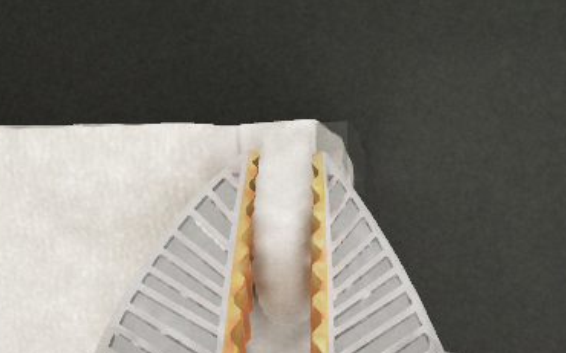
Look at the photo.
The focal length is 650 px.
Say the depth of the spot at (318, 57). I need it in cm. Tell me briefly.
Answer: The depth of the spot at (318, 57) is 24.0 centimetres.
What's the depth of the spot at (74, 272) in this frame? I need it in cm. Use a full sentence.
Answer: The spot at (74, 272) appears at a camera distance of 12.3 centimetres.
How far is the spot at (318, 57) to the spot at (438, 123)? I need it in cm. Use a full sentence.
Answer: The straight-line distance between the spot at (318, 57) and the spot at (438, 123) is 5.1 centimetres.
Which one is closer to the lens, the spot at (525, 233) or the spot at (204, 243), in this image? Use a full sentence.
Answer: Measured from the camera, the closer of the spot at (525, 233) and the spot at (204, 243) is the spot at (204, 243).
